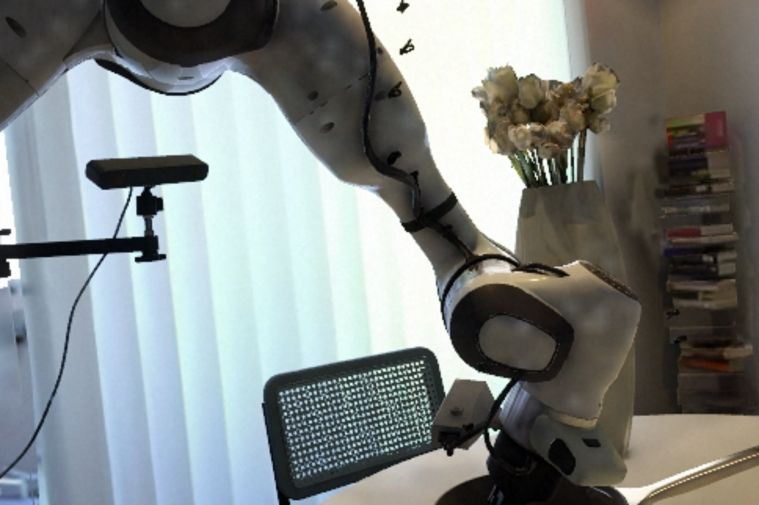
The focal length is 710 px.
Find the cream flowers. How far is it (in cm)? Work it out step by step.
Pixel: (565, 107)
Edges: (486, 124), (609, 126)
Size in pixels = sqrt((609 - 486)^2 + (126 - 124)^2) = 123 px
Physical size ≈ 19.6 cm
Distance = focal length * physical size / size in pixels = 710 * 19.6 / 123 = 113.1 cm
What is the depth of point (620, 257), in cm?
115.4
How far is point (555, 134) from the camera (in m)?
1.106
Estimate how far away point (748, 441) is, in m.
1.160
